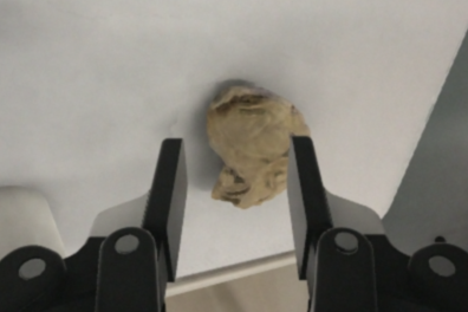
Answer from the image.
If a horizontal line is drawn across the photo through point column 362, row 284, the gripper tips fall above it.
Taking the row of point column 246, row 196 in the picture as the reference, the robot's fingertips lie above it.
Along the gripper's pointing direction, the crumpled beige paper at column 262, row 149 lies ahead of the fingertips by 11.0 centimetres.
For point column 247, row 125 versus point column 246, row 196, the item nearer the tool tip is point column 247, row 125.
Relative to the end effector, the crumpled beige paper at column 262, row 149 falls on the right.
